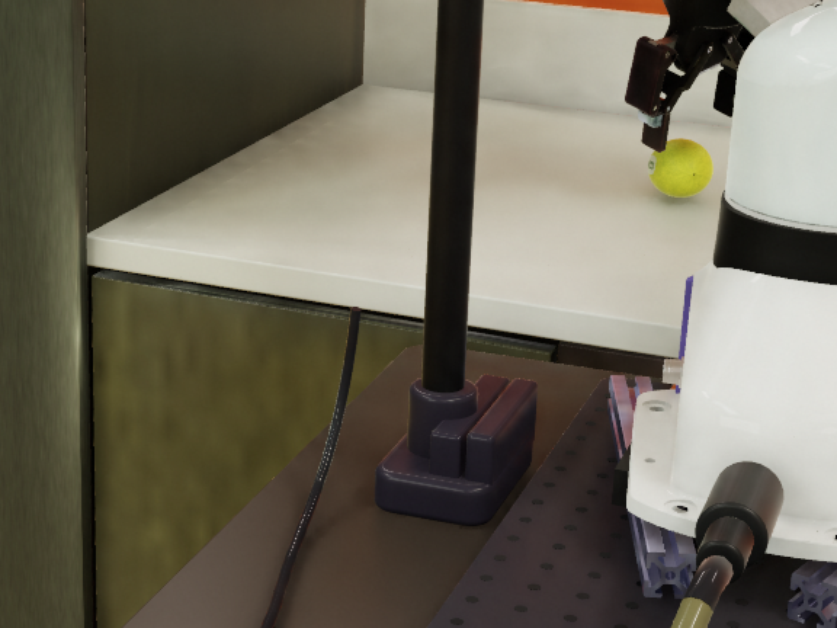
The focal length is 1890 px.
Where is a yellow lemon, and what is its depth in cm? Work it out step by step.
Pixel: (680, 169)
Endpoints: (648, 167), (713, 167)
Size in pixels = 713 − 648 = 65 px
Actual size ≈ 5.5 cm
Distance from the camera = focal length × actual size / size in pixels = 1890 × 5.5 / 65 = 159.9 cm
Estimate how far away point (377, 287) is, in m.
1.398
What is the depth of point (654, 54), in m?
1.493
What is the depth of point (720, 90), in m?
1.609
